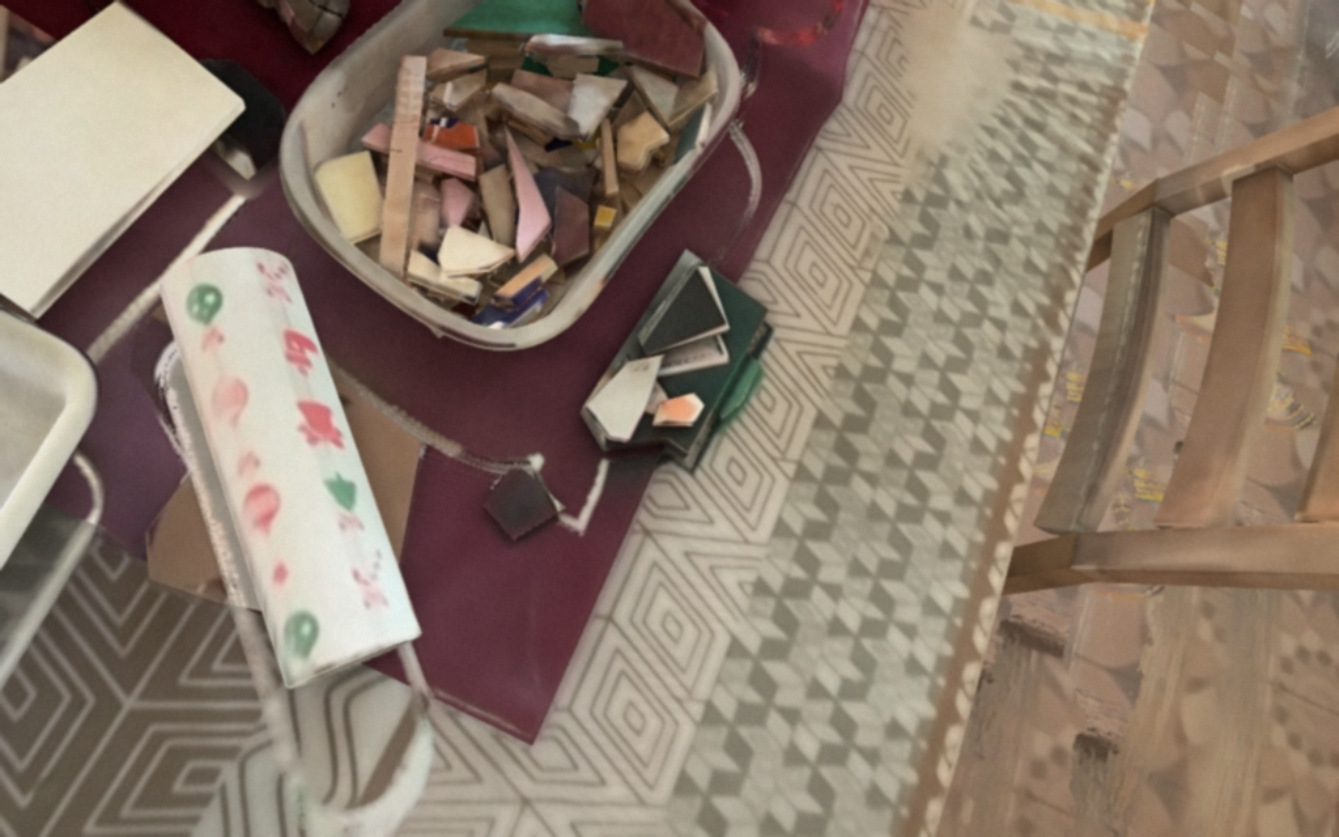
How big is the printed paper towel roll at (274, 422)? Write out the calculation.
True size ≈ 21.9 cm
Edge pixels: (217, 250), (355, 665)
Size in the image = √((355 − 217)² + (665 − 250)²) = 437 px
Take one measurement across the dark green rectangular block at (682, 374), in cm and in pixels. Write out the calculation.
True size ≈ 8.3 cm
Edge pixels: (627, 338), (734, 408)
Size in the image = √((734 − 627)² + (408 − 338)²) = 128 px
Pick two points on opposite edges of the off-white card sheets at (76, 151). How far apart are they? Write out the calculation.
True size ≈ 10.0 cm
Edge pixels: (5, 81), (140, 214)
Size in the image = √((140 − 5)² + (214 − 81)²) = 190 px
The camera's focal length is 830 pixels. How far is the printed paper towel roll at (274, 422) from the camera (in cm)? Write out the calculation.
Depth = focal length × true size ÷ size in the image = 830 × 21.9 ÷ 437 = 41.6 cm
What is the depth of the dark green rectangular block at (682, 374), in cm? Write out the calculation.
Depth = focal length × true size ÷ size in the image = 830 × 8.3 ÷ 128 = 53.8 cm
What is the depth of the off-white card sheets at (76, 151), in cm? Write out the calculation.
Depth = focal length × true size ÷ size in the image = 830 × 10.0 ÷ 190 = 43.7 cm
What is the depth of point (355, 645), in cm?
38.4
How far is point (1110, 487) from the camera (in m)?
0.714
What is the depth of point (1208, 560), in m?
0.580
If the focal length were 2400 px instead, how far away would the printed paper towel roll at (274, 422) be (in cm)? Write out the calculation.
Depth = focal length × true size ÷ size in the image = 2400 × 21.9 ÷ 437 = 120.3 cm
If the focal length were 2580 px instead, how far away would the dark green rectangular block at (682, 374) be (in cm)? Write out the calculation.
Depth = focal length × true size ÷ size in the image = 2580 × 8.3 ÷ 128 = 167.3 cm
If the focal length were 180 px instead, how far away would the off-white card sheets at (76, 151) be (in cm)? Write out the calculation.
Depth = focal length × true size ÷ size in the image = 180 × 10.0 ÷ 190 = 9.5 cm
